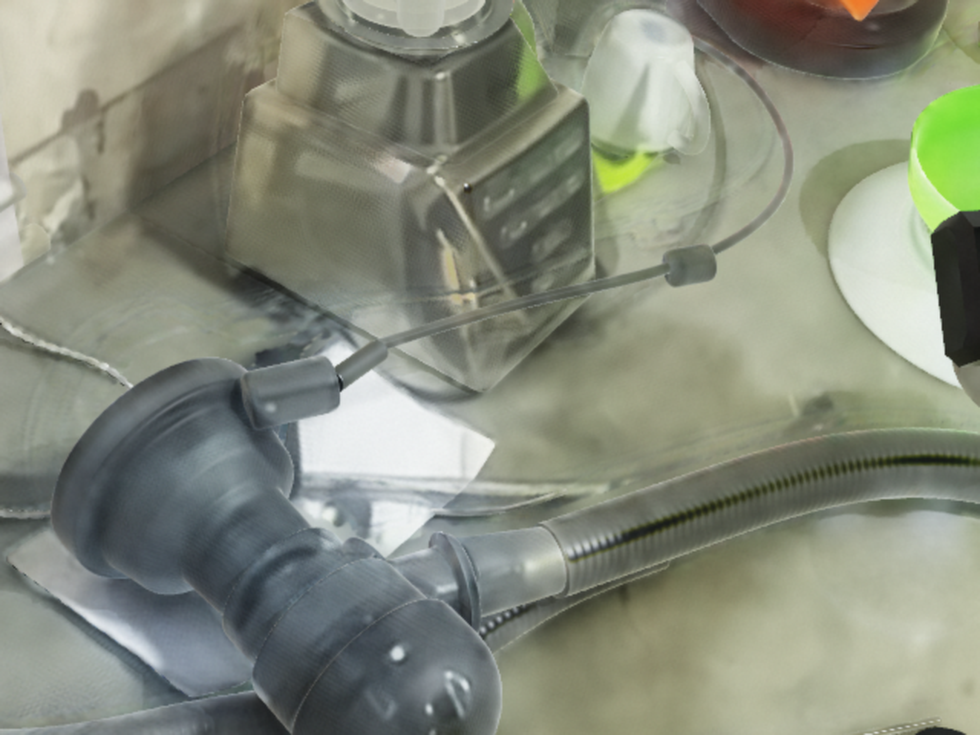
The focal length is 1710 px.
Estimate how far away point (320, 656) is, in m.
0.687
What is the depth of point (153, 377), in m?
0.743
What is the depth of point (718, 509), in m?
0.810
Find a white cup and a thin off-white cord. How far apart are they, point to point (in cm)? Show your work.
White cup: at (650, 72), depth ≈ 103.6 cm
Thin off-white cord: at (84, 359), depth ≈ 89.6 cm
Offset in the image plane ≈ 35.5 cm
Depth offset = 103.6 − 89.6 = 14.0 cm
Distance = √(offset in the image plane² + depth offset²) = √(35.5² + 14.0²) = 38.2 cm
